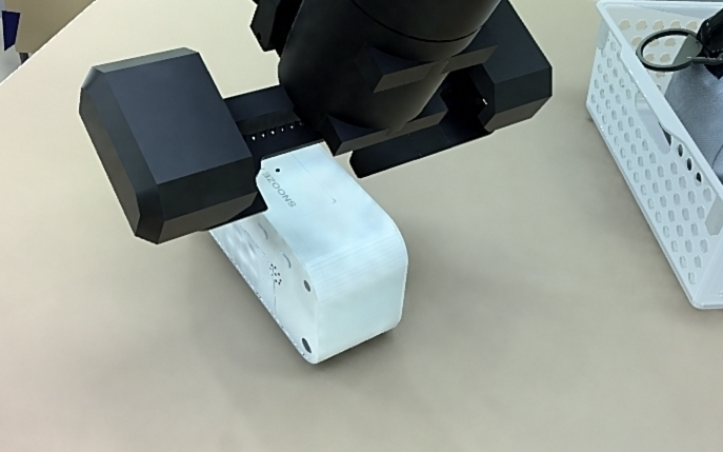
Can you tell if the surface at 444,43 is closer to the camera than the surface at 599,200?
yes
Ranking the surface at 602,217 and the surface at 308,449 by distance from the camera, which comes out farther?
the surface at 602,217
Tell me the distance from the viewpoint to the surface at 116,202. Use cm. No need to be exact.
47 cm
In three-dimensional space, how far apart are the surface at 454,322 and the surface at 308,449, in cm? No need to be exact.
10 cm
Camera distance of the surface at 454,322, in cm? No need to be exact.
42 cm
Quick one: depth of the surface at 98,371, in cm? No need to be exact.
38 cm
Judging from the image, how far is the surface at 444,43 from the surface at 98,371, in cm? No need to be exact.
23 cm
